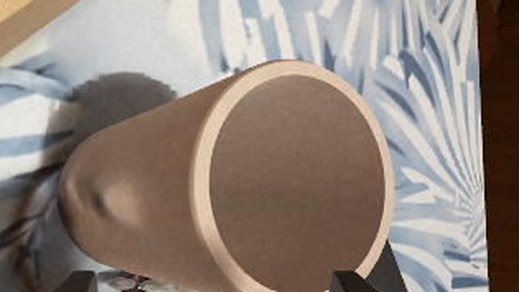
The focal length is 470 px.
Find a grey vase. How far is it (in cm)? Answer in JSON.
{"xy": [221, 160], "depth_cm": 26.7}
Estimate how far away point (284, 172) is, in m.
0.228
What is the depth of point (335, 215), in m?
0.196
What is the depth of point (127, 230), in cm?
18.4
